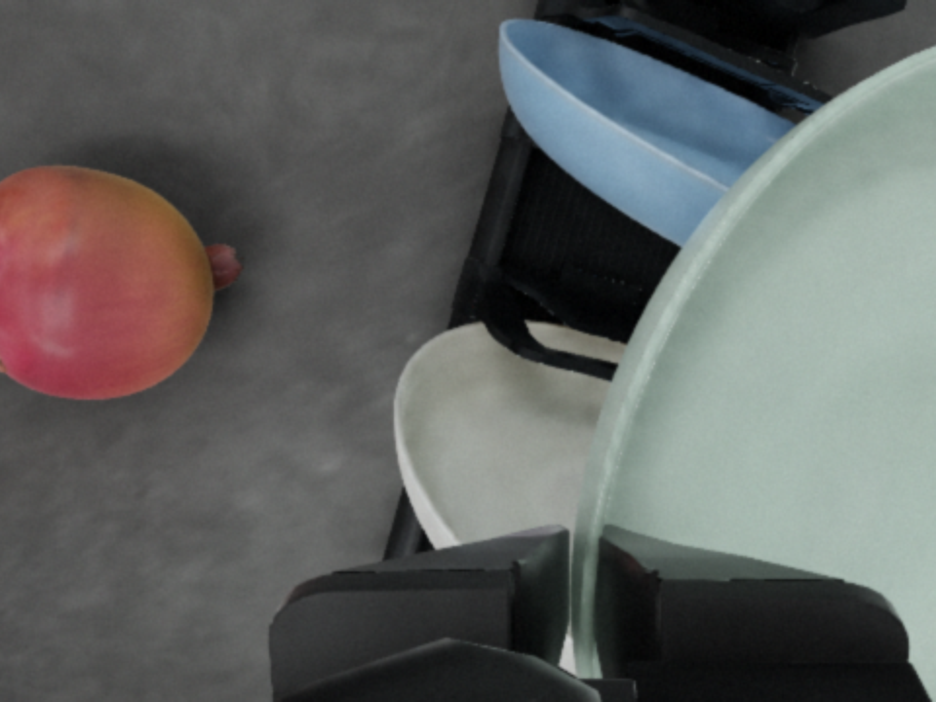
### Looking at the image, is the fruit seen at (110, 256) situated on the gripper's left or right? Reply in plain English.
To reach the fruit seen at (110, 256), the hand has to go left.

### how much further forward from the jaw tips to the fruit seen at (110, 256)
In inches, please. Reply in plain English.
Projected onto the approach axis, the distance from the fingertips to the fruit seen at (110, 256) comes to 5.4 inches.

